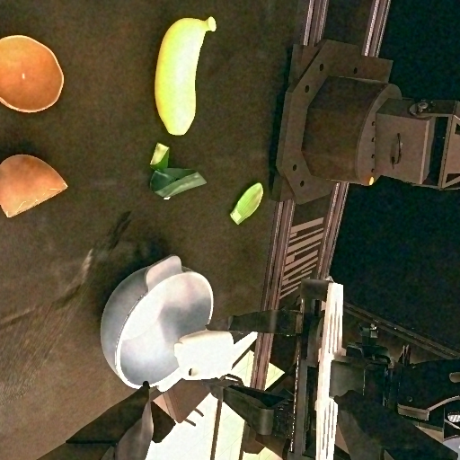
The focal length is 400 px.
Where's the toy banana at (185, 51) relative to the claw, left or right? Left!
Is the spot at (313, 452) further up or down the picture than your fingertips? The spot at (313, 452) is further down in the picture.
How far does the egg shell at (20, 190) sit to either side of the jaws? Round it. 13 centimetres left, approximately.
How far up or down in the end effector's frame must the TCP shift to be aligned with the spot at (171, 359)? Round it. Shift 20 centimetres down.
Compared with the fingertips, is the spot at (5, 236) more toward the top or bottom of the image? The spot at (5, 236) is closer to the top edge than the fingertips.
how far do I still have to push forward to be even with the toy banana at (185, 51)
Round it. 25 centimetres in the pointing direction.
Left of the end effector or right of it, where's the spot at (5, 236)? Confirmed: left.
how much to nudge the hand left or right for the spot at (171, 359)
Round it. Maybe 7 centimetres left.
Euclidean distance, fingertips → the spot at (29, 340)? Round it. Roughly 28 centimetres.
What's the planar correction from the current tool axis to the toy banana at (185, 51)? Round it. It's 4 centimetres left and 10 centimetres up.
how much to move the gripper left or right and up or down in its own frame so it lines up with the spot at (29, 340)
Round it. Go 17 centimetres left and 12 centimetres down.
